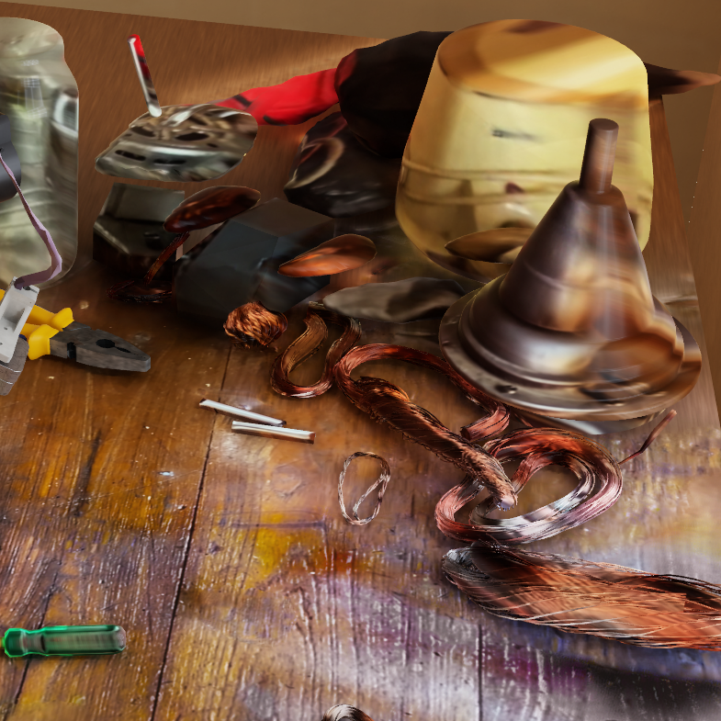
Prompt: Range to the dark brown stepped cone located at (597, 328)?
A) 1.49 meters B) 3.25 meters C) 0.31 meters D) 0.68 meters
Response: A

Prompt: Could you estimate how far the spot at pixel (167, 160) is from the camera?
A) 1.63 meters B) 2.90 meters
Response: A

Prompt: Say the depth of the green handled screwdriver located at (114, 640).
A) 1.24 meters B) 2.51 meters C) 5.07 meters
Response: A

Prompt: Guess how far the yellow handled pliers located at (125, 356) is from the lens.
A) 0.79 meters B) 1.51 meters
Response: B

Prompt: What's the camera's distance to the copper wire tuft located at (695, 612)?
A) 1.30 meters B) 0.76 meters
Response: A

